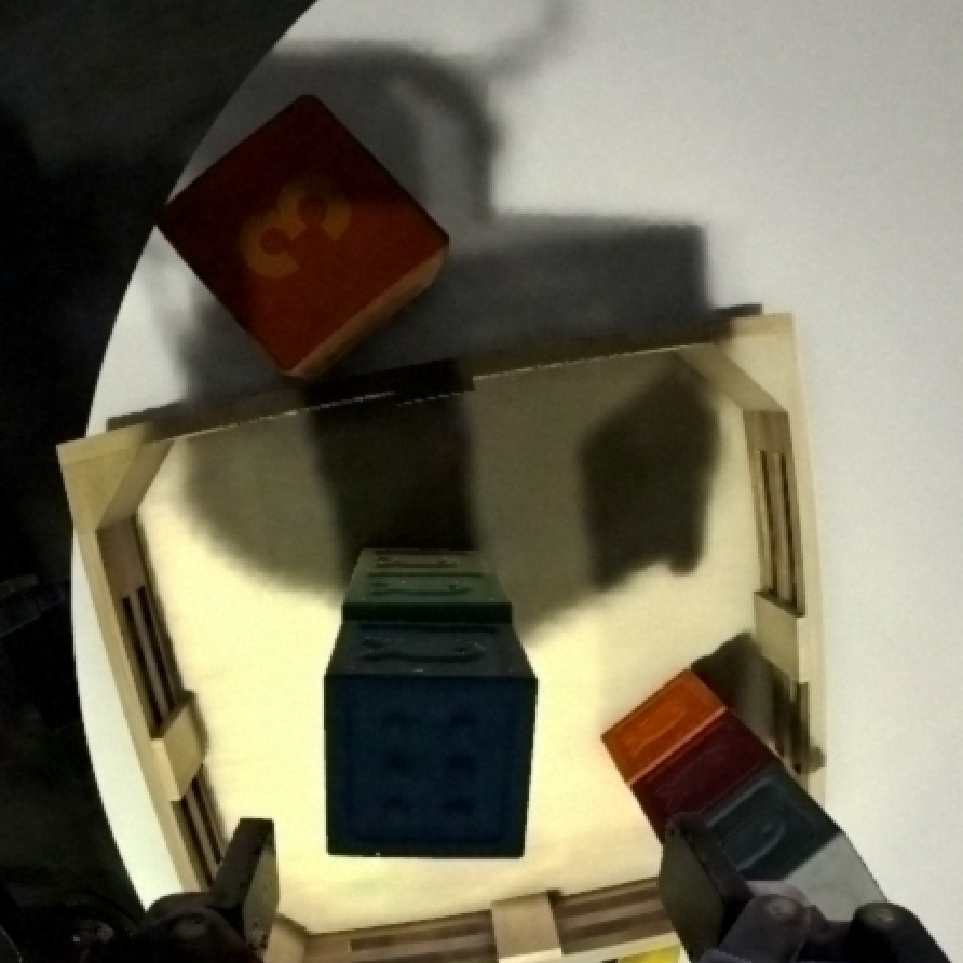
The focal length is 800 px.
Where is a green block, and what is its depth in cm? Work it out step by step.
Location: (473, 599)
Edges: (345, 595), (509, 599)
Apparent size = √((509 − 345)² + (599 − 595)²) = 164 px
Physical size ≈ 5.3 cm
Distance = focal length × physical size ÷ apparent size = 800 × 5.3 ÷ 164 = 25.9 cm
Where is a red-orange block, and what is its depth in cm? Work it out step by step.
Location: (646, 726)
Edges: (615, 764), (705, 686)
Apparent size = √((705 − 615)² + (764 − 686)²) = 119 px
Physical size ≈ 5.3 cm
Distance = focal length × physical size ÷ apparent size = 800 × 5.3 ÷ 119 = 35.6 cm
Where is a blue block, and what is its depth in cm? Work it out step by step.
Location: (387, 722)
Edges: (324, 738), (532, 743)
Apparent size = √((532 − 324)² + (743 − 738)²) = 208 px
Physical size ≈ 5.4 cm
Distance = focal length × physical size ÷ apparent size = 800 × 5.4 ÷ 208 = 20.8 cm
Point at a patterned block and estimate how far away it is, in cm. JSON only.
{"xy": [273, 232], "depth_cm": 24.9}
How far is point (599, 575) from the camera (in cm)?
35.4
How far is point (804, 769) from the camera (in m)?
0.33
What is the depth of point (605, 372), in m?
0.33
